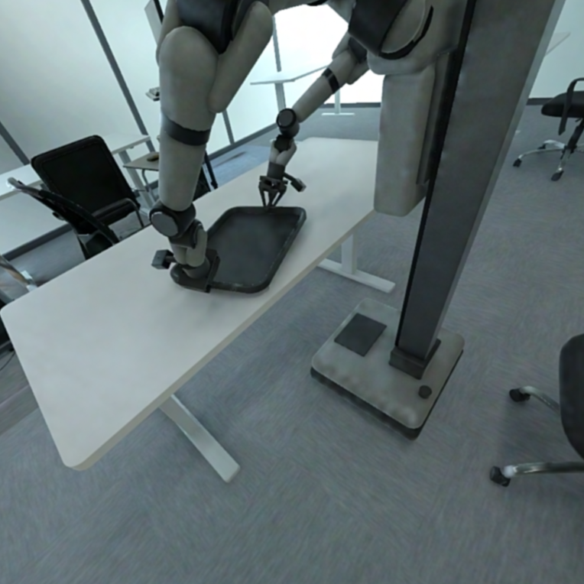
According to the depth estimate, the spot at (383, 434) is 1.091 metres from the camera.
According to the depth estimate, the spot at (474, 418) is 1.100 metres from the camera.
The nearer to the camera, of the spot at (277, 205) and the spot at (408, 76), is the spot at (408, 76).
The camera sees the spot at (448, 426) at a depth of 1.089 metres.
